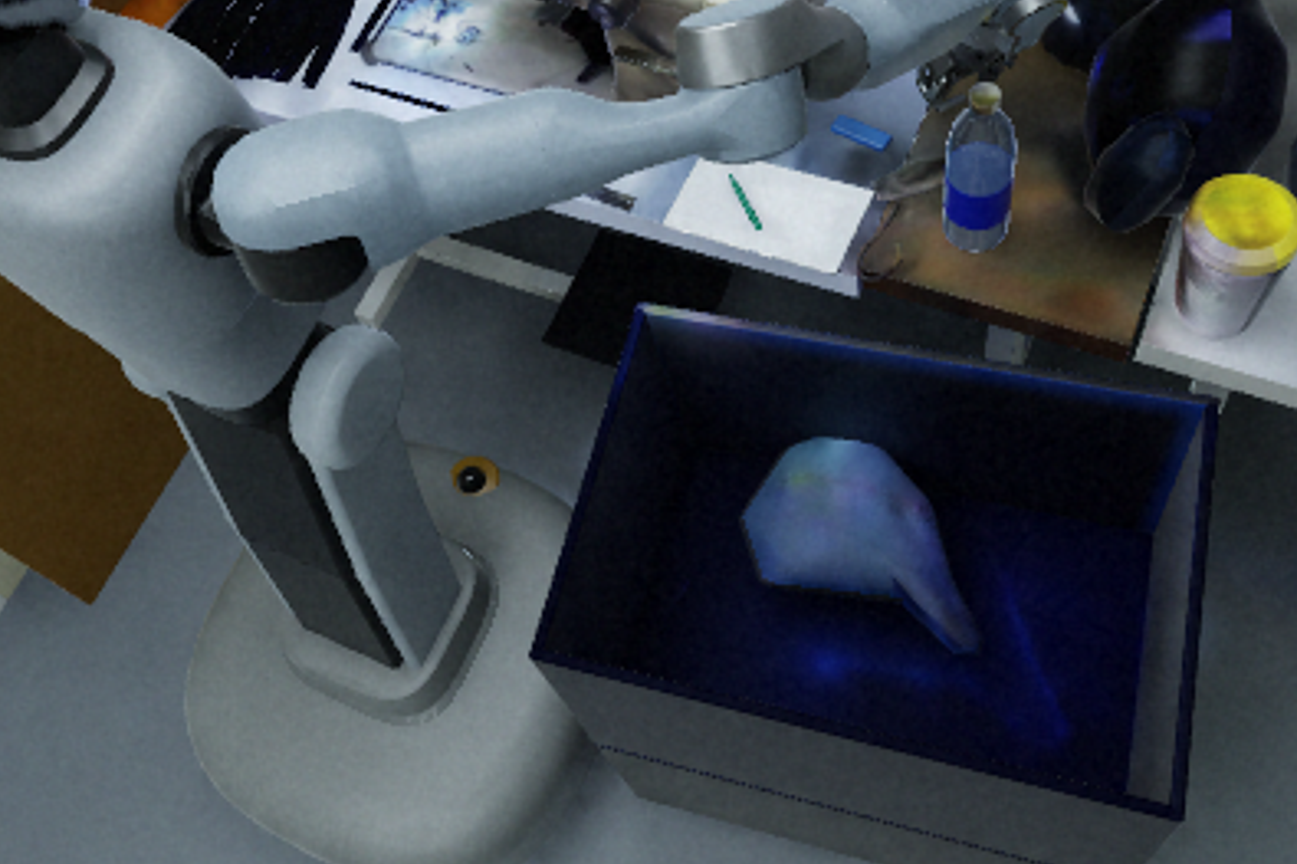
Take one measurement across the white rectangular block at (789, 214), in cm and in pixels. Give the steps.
True span: about 20.0 cm
Opposite edges: (683, 184), (852, 233)
Span in pixels = sqrt((852 - 683)^2 + (233 - 184)^2) = 176 px
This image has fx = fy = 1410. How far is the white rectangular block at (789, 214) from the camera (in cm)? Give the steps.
Distance from the camera = focal length * true span / span in pixels = 1410 * 20.0 / 176 = 160.2 cm
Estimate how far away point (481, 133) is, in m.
1.025
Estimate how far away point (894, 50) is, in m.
1.127
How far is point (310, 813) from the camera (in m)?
1.788
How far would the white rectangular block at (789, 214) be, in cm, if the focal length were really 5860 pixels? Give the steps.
Distance from the camera = focal length * true span / span in pixels = 5860 * 20.0 / 176 = 665.9 cm
